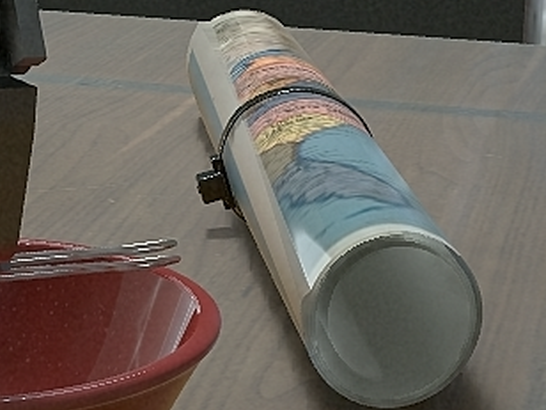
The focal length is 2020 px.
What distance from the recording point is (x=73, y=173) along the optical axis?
983 millimetres

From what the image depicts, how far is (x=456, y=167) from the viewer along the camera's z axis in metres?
1.014

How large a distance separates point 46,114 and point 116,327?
0.462 m

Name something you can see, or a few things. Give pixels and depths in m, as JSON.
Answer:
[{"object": "rolled map", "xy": [364, 263], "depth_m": 0.813}]

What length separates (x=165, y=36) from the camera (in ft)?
4.379

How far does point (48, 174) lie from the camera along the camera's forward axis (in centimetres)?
97.8

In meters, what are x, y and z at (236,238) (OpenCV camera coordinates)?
(-0.016, 0.015, 0.881)

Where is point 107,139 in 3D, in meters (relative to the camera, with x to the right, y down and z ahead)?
(-0.086, -0.034, 1.052)

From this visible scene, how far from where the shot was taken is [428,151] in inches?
41.14

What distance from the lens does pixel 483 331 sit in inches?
30.29

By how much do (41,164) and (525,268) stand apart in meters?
0.270

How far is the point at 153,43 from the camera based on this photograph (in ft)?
4.297

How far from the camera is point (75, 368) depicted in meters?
0.662

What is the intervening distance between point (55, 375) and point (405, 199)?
0.141 metres

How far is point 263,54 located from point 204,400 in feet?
1.035
